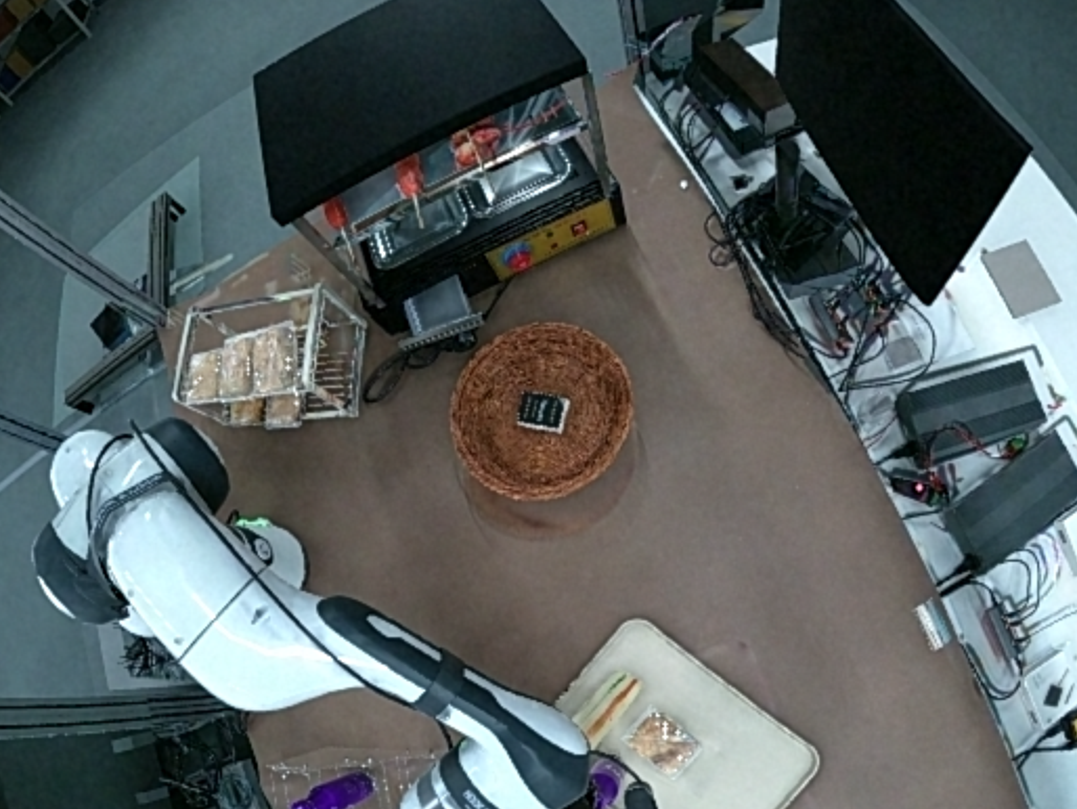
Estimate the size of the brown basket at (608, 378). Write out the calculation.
Actual span: about 29.7 cm
Edges: (450, 411), (632, 411)
Span in the image = 632 - 450 = 182 px
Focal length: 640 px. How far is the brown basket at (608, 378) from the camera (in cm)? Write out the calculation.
Depth = focal length * actual span / span in the image = 640 * 29.7 / 182 = 104.4 cm
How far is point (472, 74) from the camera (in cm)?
77.8
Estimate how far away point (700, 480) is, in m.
0.993
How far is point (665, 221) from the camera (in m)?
1.153
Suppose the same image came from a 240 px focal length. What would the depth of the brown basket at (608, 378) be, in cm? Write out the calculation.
Depth = focal length * actual span / span in the image = 240 * 29.7 / 182 = 39.2 cm
